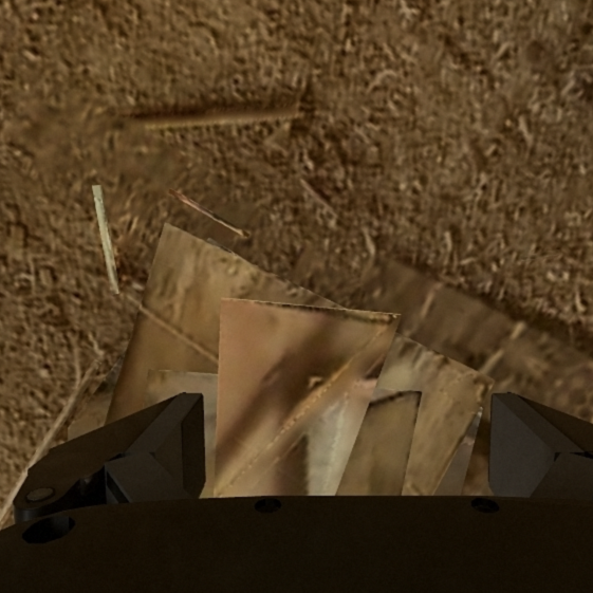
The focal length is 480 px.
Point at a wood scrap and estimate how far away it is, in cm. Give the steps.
Location: (312, 391)
Opposite edges: (217, 397), (365, 411)
Apparent size = √((365 - 217)² + (411 - 397)²) = 149 px
Real size ≈ 5.7 cm
Distance = focal length × real size / apparent size = 480 × 5.7 / 149 = 18.4 cm
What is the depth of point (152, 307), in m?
0.184
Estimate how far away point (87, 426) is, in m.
0.194
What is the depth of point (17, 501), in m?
0.079
